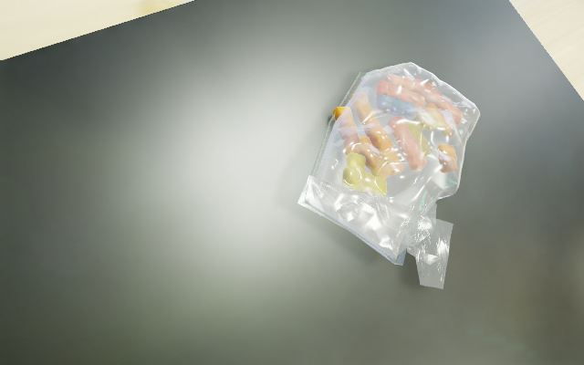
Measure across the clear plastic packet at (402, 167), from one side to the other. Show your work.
Actual size ~ 9.0 cm
Opposite edges: (323, 137), (457, 189)
Size in the image = sqrt((457 - 323)**2 + (189 - 137)**2) = 144 px
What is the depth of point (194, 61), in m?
0.333
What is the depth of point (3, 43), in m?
1.058
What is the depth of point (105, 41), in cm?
31.6
